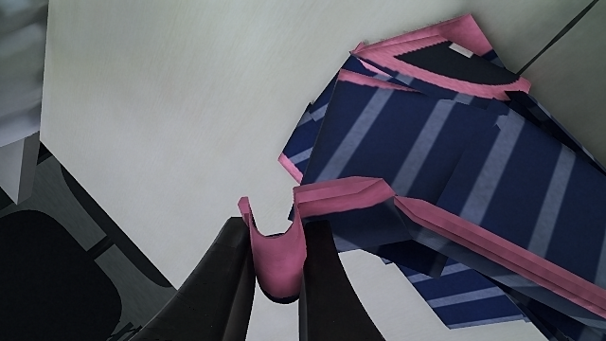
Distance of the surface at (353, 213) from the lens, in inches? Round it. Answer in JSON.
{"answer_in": 6}

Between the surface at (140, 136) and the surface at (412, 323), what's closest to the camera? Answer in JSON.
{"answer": "surface at (412, 323)"}

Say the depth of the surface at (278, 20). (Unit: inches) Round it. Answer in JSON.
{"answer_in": 16}

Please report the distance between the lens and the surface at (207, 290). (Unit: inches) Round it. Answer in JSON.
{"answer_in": 5}

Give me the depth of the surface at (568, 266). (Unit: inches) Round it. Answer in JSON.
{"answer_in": 8}

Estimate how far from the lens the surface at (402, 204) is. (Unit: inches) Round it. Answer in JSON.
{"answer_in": 5}

